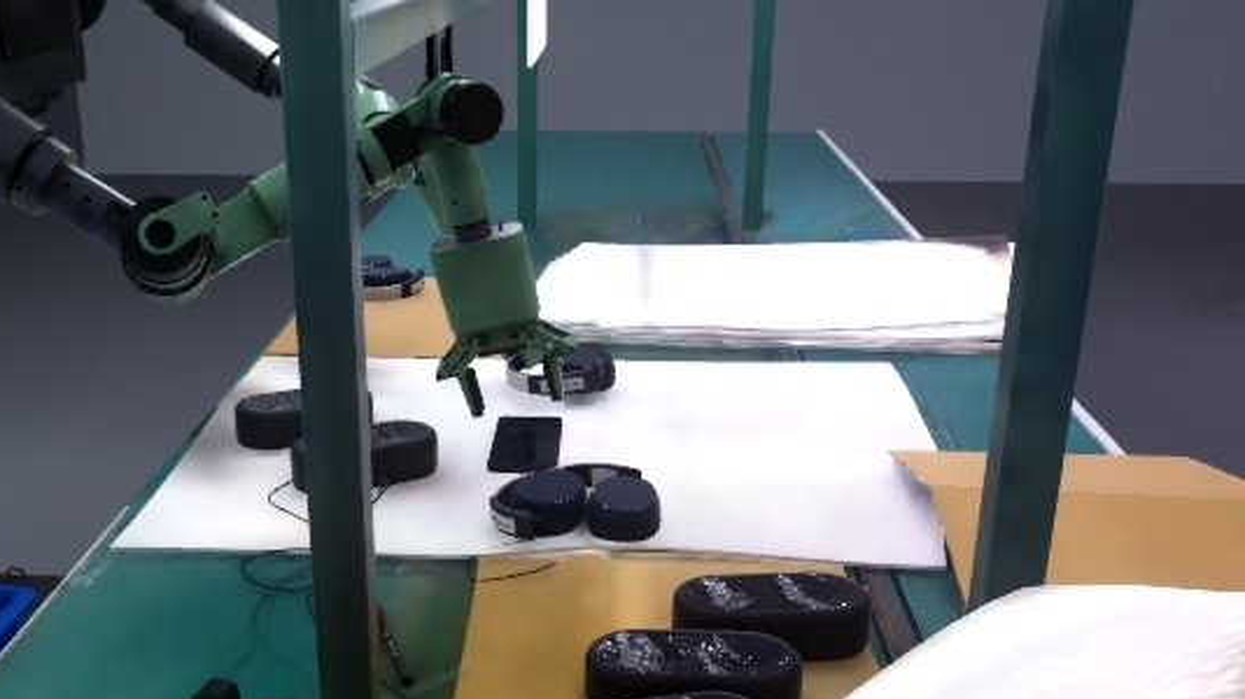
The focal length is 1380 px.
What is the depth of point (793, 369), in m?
1.91
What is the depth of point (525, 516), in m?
1.36
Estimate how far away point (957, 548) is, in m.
1.31
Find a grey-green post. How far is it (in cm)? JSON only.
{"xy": [327, 92], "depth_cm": 84.4}
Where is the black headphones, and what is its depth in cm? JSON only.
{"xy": [553, 492], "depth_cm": 140.0}
